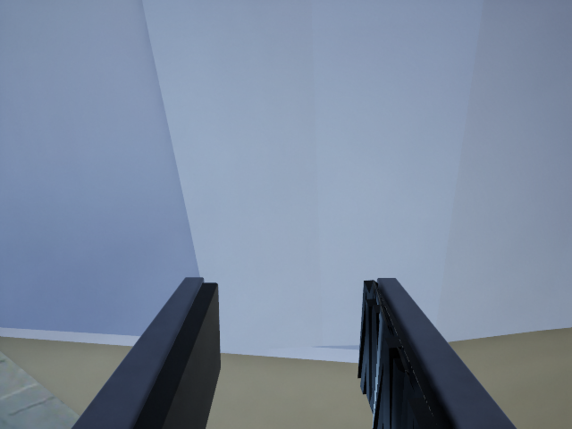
**Question:** in the picture how much farther away the spot at pixel (262,226) is than the spot at pixel (206,380)
Measure in m.
**Answer:** 0.117 m.

**Question:** Give me the direct distance from the spot at pixel (206,380) to the spot at pixel (406,173). Measure in m.
**Answer:** 0.125 m.

**Question:** What's the depth to the spot at pixel (442,270)? Measure in m.
**Answer:** 0.211 m.

**Question:** camera to the spot at pixel (271,10) distance pls
Measure in m.
**Answer:** 0.155 m.

**Question:** Tell me the distance from the camera to the spot at pixel (406,173). Measure in m.
**Answer:** 0.186 m.

**Question:** Which is closer to where the photo was taken from, the spot at pixel (471,167) or the spot at pixel (327,271)?
**Answer:** The spot at pixel (471,167).

